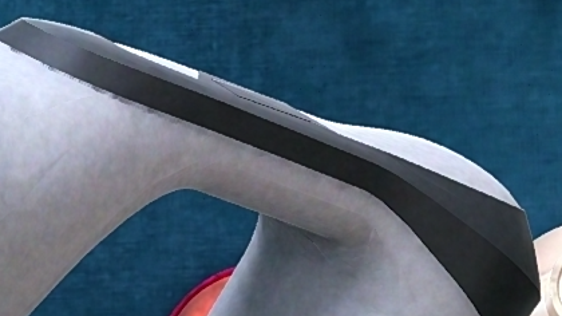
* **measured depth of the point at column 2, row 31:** 157 cm
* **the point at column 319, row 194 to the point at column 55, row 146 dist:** 13 cm
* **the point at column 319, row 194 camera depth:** 163 cm
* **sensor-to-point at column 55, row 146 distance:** 153 cm
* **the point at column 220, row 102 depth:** 159 cm
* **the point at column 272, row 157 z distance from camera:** 161 cm
